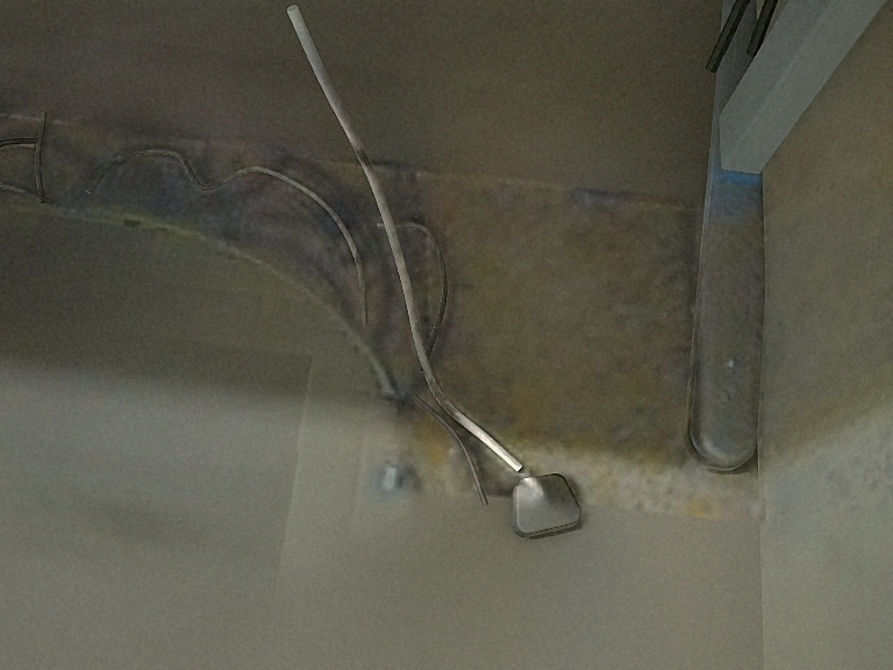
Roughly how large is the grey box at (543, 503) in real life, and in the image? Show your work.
True span ≈ 6.5 cm
Edges: (512, 510), (575, 497)
Span in pixels = √((575 - 512)² + (510 - 497)²) = 64 px
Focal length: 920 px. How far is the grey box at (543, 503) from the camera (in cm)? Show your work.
Depth = focal length × true span / span in pixels = 920 × 6.5 / 64 = 93.4 cm
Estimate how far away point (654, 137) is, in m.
1.137
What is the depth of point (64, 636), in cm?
84.7
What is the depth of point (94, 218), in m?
1.020
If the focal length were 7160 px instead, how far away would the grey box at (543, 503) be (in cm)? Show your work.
Depth = focal length × true span / span in pixels = 7160 × 6.5 / 64 = 727.2 cm
